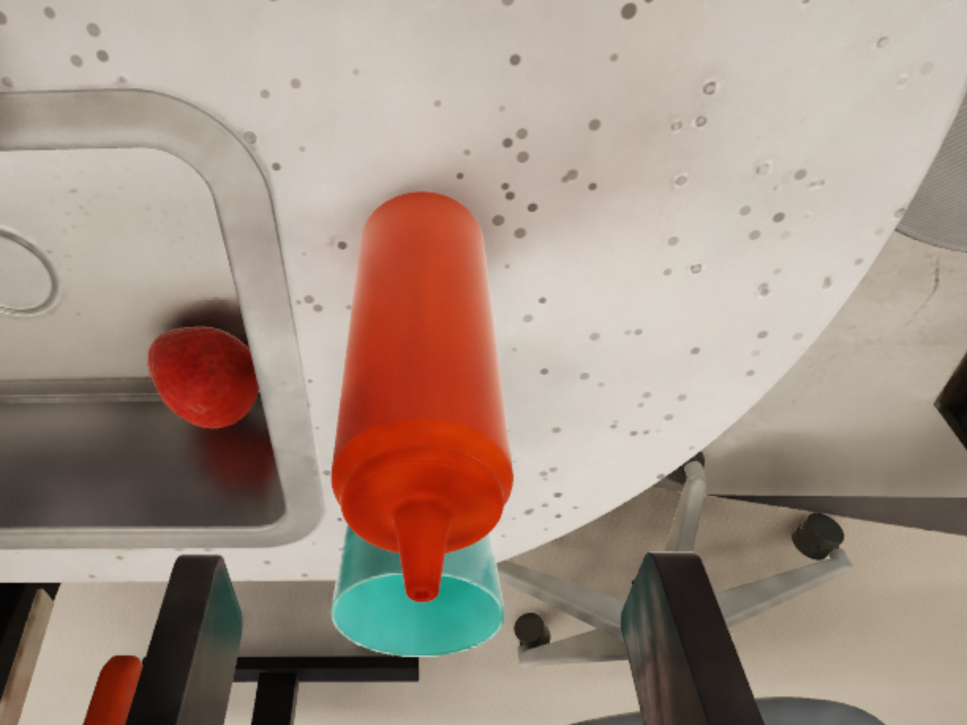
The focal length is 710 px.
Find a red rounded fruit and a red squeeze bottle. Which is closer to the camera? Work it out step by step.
Red rounded fruit: at (218, 386), depth ~ 27.3 cm
Red squeeze bottle: at (428, 450), depth ~ 11.9 cm
Comparison: 11.9 < 27.3
Closer: red squeeze bottle
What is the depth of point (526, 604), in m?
1.404
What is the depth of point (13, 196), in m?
0.257
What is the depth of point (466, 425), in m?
0.123
